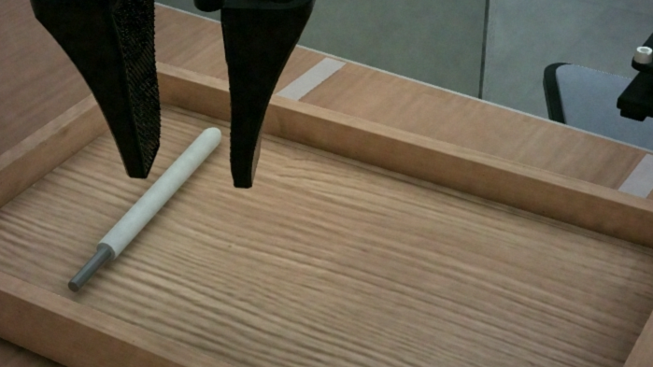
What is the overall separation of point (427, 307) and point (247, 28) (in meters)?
0.136

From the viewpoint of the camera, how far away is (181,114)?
52.5 centimetres

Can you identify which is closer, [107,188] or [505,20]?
[107,188]

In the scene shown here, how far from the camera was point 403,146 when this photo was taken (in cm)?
47.7

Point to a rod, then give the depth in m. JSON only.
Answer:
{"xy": [182, 168], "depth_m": 0.475}

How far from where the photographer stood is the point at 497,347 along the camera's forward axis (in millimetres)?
397

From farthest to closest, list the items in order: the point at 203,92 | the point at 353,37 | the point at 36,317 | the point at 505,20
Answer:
the point at 505,20 > the point at 353,37 > the point at 203,92 > the point at 36,317

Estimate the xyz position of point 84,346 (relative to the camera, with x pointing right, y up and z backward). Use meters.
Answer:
(-0.078, -0.053, -0.390)

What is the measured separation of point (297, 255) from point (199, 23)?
21.9 centimetres

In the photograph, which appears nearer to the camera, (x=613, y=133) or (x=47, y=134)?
(x=47, y=134)

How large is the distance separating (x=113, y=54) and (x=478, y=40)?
1185 millimetres

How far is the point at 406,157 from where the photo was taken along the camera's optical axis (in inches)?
18.85

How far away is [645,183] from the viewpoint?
0.495 m

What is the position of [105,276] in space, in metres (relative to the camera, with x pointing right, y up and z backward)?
(-0.079, -0.033, -0.429)

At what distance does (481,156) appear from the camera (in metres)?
0.466

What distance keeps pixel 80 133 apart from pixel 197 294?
113 millimetres

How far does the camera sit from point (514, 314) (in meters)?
0.411

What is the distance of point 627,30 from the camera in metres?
2.263
